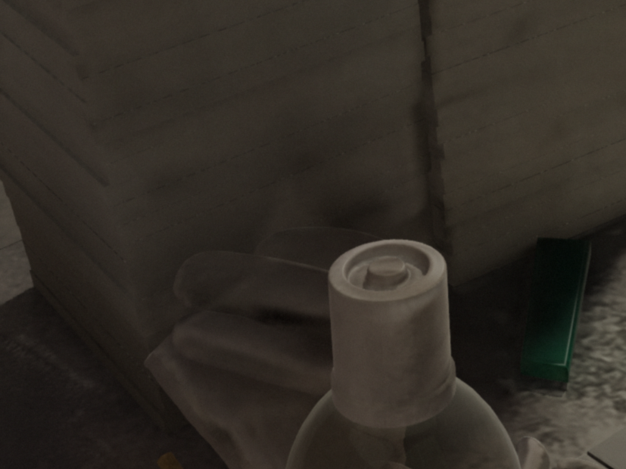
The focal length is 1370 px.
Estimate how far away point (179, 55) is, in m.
0.535
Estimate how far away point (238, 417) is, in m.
0.536
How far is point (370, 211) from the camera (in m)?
0.630
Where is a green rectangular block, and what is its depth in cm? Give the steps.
Location: (557, 301)
Edges: (528, 304), (580, 311)
Size in pixels = √((580 - 528)² + (311 - 304)²) = 52 px
Real size ≈ 2.5 cm
Depth = focal length · real size / size in pixels = 1370 · 2.5 / 52 = 65.9 cm
